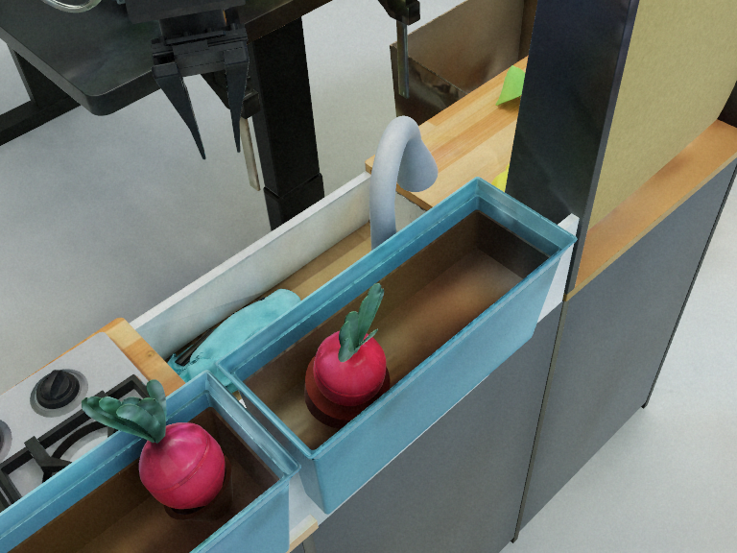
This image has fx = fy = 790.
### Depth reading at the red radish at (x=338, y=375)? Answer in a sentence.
I'd say 0.516 metres.

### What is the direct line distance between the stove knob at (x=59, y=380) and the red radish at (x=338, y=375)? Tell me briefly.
Estimated: 0.307 metres.

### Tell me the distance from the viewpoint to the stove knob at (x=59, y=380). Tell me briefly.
0.690 metres from the camera.

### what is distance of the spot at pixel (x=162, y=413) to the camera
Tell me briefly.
Somewhere near 0.457 metres.

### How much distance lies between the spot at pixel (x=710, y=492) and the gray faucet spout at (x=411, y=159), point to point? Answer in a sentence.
My estimate is 0.871 metres.

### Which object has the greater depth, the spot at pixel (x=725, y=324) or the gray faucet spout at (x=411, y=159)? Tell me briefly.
The spot at pixel (x=725, y=324).

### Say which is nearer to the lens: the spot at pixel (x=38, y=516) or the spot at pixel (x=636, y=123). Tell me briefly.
The spot at pixel (x=38, y=516), it seems.

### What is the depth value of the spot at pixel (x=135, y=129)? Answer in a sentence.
The depth is 1.929 metres.

